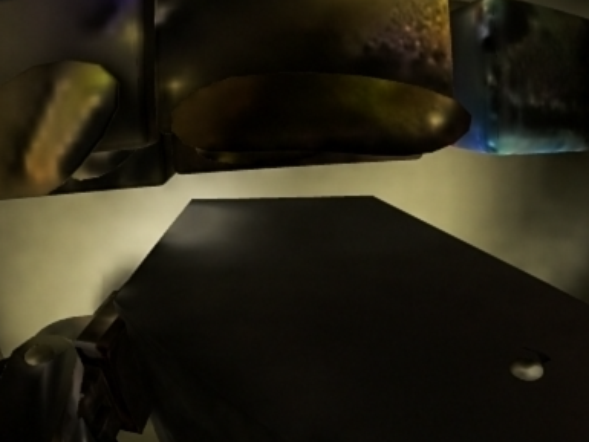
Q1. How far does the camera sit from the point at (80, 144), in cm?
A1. 11.8

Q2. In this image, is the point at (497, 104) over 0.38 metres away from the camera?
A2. nope

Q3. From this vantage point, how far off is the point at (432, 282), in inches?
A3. 2.6

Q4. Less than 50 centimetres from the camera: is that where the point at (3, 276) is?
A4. yep

